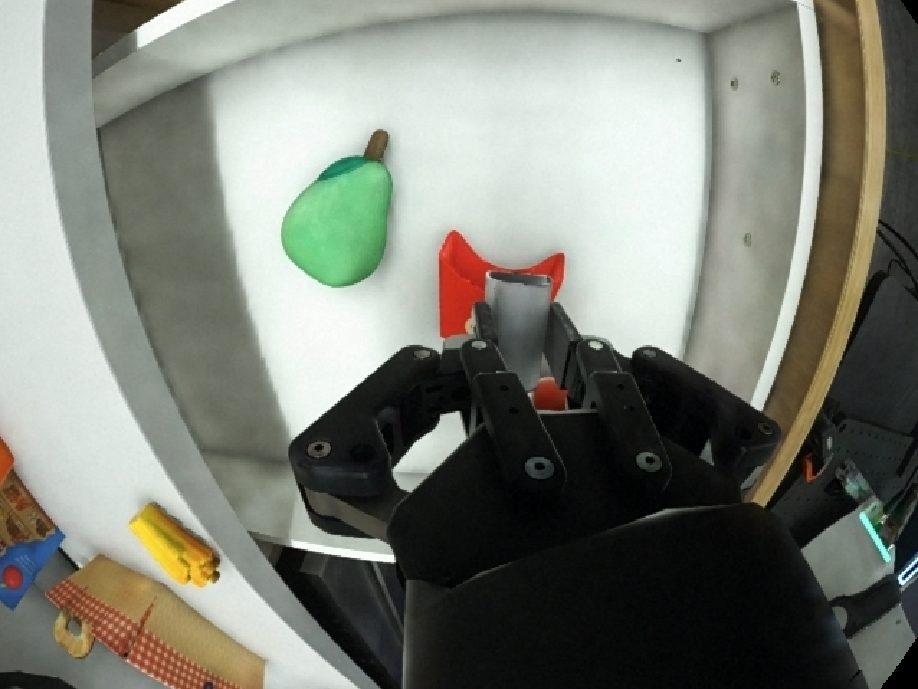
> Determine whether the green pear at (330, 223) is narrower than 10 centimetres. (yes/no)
yes
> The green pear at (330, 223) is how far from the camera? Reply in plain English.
It's 20 centimetres away.
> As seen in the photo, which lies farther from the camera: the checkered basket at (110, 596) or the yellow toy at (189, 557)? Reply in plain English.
Farther: the checkered basket
